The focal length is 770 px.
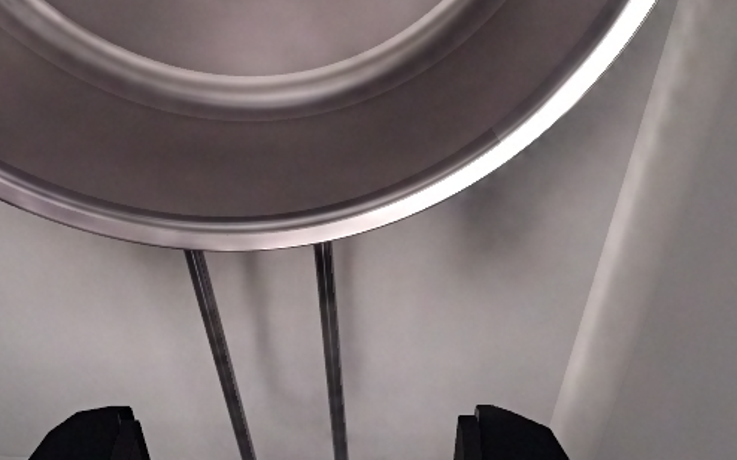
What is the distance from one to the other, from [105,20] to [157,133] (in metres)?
0.018

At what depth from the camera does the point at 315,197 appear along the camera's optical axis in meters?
0.093

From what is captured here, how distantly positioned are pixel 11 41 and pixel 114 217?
0.102 ft

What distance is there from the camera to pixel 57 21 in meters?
0.106

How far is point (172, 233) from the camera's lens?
0.301ft

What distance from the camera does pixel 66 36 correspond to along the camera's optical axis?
0.350 feet

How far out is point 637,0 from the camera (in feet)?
0.248

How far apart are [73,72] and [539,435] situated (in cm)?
7.8

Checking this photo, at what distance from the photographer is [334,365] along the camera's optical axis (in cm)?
11.2

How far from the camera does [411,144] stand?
0.309ft

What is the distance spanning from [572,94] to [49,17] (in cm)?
7.1

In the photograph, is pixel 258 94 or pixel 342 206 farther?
pixel 258 94

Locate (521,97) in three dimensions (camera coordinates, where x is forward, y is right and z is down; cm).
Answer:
(8.4, 1.7, -1.4)

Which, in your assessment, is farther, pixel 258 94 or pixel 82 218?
pixel 258 94

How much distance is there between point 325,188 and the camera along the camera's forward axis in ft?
0.309

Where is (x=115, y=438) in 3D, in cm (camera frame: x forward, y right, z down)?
(9.2, -3.0, 2.5)

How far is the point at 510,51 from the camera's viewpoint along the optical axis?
0.301 ft

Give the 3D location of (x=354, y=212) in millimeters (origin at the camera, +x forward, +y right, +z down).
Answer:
(90, -2, -2)

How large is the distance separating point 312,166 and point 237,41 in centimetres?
2.3
